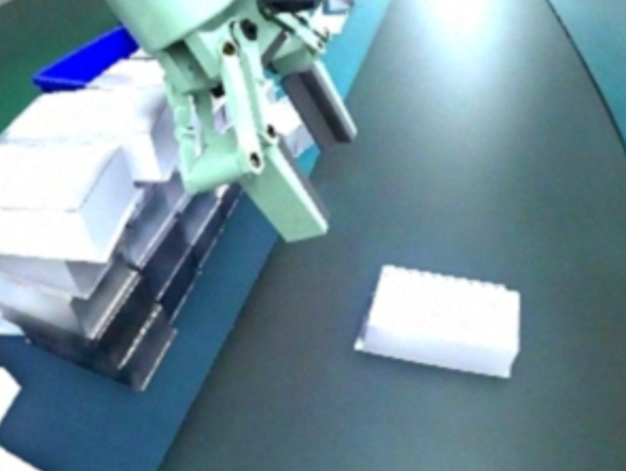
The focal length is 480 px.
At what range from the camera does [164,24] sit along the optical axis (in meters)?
0.159

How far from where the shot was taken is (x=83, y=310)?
0.781 feet

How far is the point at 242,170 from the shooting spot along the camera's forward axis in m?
0.171

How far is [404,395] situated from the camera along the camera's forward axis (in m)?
0.300

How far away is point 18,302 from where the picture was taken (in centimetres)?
24.9

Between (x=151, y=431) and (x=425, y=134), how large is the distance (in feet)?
1.345

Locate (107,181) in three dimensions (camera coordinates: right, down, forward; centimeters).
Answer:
(-9.3, -2.4, 20.4)

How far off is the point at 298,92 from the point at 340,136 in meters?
0.036

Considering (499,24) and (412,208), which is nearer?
(412,208)

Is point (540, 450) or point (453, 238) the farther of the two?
point (453, 238)

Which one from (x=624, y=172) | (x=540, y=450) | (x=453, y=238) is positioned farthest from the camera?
(x=624, y=172)

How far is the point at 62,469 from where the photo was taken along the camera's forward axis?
245 mm

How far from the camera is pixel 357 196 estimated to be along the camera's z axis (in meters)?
0.448

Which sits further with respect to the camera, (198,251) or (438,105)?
(438,105)

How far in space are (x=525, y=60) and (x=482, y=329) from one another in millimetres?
554

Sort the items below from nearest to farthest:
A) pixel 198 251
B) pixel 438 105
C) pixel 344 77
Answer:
pixel 198 251 → pixel 438 105 → pixel 344 77

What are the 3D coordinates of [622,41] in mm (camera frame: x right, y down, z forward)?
(605, -352, 745)

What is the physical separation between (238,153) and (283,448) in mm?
191

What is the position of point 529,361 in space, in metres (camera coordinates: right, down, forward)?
(0.153, 0.090, 0.311)

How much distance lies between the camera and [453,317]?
1.000 feet

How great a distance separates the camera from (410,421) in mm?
286

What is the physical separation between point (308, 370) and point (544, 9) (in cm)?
95.7

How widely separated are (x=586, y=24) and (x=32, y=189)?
1.002 metres
